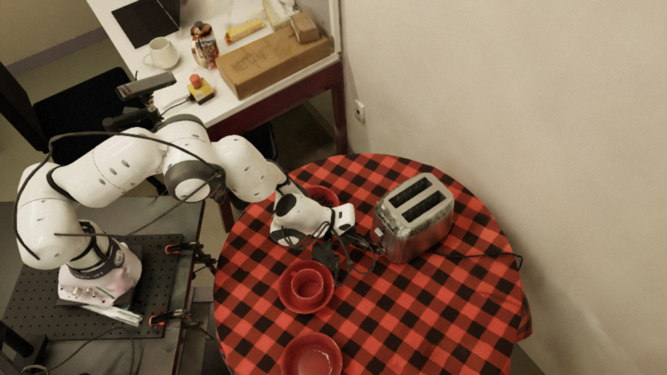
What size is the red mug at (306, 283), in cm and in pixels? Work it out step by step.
Real span ≈ 10.9 cm
Edge pixels: (306, 268), (308, 306)
Apparent span = √((308 − 306)² + (306 − 268)²) = 38 px
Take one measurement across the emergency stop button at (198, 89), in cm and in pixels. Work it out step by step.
Real span ≈ 10.6 cm
Edge pixels: (187, 86), (214, 94)
Apparent span = √((214 − 187)² + (94 − 86)²) = 28 px
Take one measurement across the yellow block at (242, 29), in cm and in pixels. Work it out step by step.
Real span ≈ 19.0 cm
Edge pixels: (224, 39), (261, 20)
Apparent span = √((261 − 224)² + (39 − 20)²) = 42 px
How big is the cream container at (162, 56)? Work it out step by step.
Real span ≈ 12.8 cm
Edge pixels: (159, 67), (163, 37)
Apparent span = √((163 − 159)² + (67 − 37)²) = 30 px
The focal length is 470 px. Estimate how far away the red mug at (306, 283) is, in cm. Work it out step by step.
Depth = focal length × real span ÷ apparent span = 470 × 10.9 ÷ 38 = 134.8 cm
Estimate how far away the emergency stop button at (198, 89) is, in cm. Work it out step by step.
Depth = focal length × real span ÷ apparent span = 470 × 10.6 ÷ 28 = 177.9 cm
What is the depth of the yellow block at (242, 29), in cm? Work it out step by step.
Depth = focal length × real span ÷ apparent span = 470 × 19.0 ÷ 42 = 212.6 cm
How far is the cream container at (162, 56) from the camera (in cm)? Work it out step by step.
Depth = focal length × real span ÷ apparent span = 470 × 12.8 ÷ 30 = 200.5 cm
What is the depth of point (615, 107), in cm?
99.9
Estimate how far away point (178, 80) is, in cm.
194.4
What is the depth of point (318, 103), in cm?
259.7
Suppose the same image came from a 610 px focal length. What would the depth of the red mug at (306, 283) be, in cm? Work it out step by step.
Depth = focal length × real span ÷ apparent span = 610 × 10.9 ÷ 38 = 175.0 cm
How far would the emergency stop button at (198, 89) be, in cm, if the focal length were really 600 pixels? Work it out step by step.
Depth = focal length × real span ÷ apparent span = 600 × 10.6 ÷ 28 = 227.1 cm
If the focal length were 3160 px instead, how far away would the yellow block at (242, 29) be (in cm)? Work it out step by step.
Depth = focal length × real span ÷ apparent span = 3160 × 19.0 ÷ 42 = 1429.5 cm
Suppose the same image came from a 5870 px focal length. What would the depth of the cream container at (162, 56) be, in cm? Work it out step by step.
Depth = focal length × real span ÷ apparent span = 5870 × 12.8 ÷ 30 = 2504.5 cm
